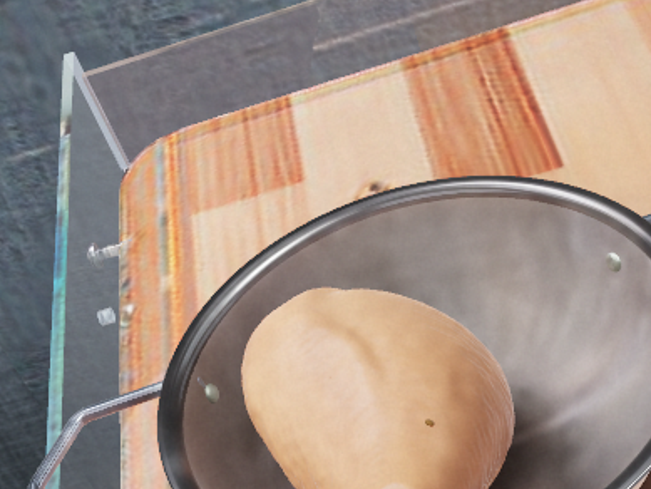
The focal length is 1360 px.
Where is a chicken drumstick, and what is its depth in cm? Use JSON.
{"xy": [399, 436], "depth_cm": 21.6}
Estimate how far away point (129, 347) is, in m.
0.318
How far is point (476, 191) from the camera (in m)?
0.271
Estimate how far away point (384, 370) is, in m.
0.226
